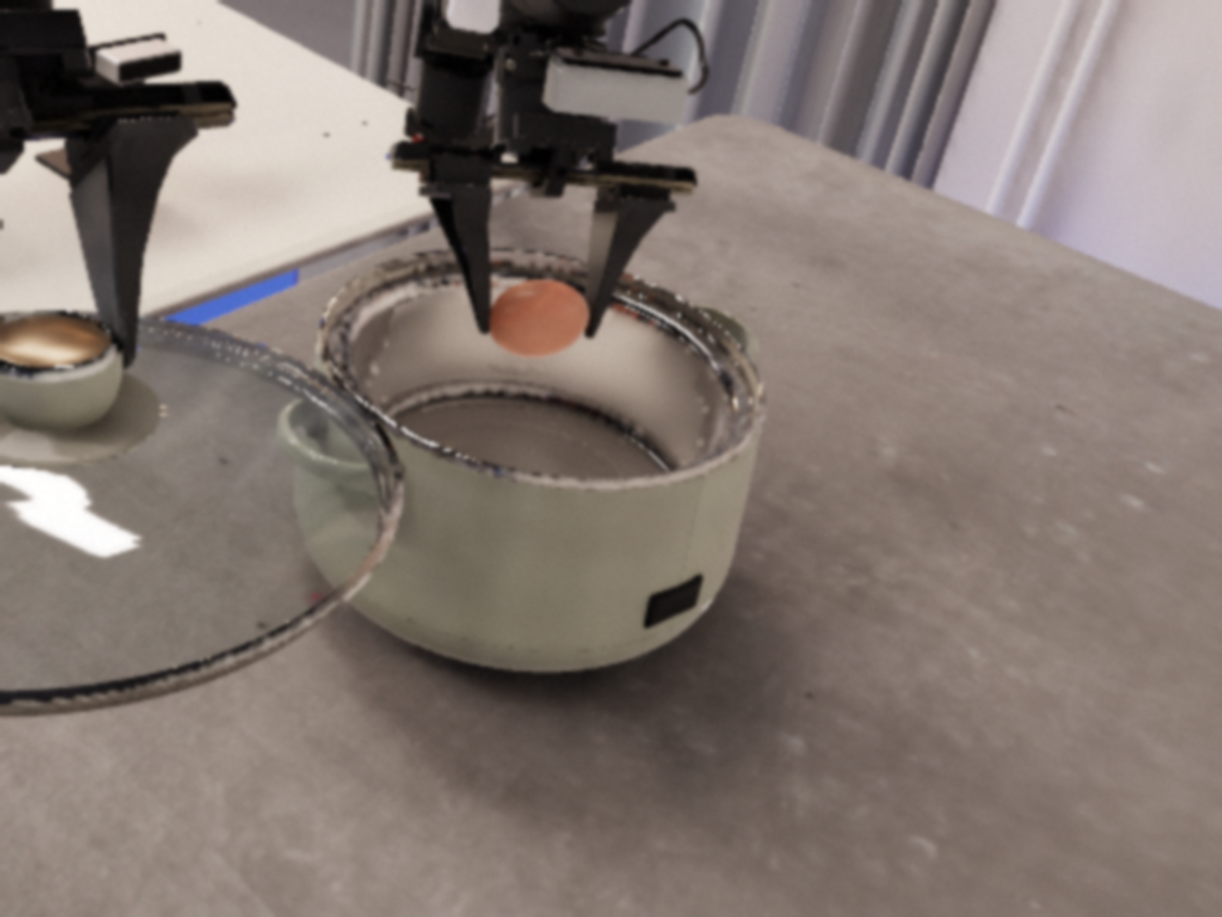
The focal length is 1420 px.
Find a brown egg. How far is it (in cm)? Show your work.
Pixel: (545, 306)
Edges: (489, 318), (589, 318)
Size in the image = 589 − 489 = 100 px
Physical size ≈ 5.4 cm
Depth = focal length × physical size / size in the image = 1420 × 5.4 / 100 = 76.7 cm
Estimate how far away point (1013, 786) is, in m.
0.743
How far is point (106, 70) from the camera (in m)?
1.009
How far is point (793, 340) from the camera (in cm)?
111.9
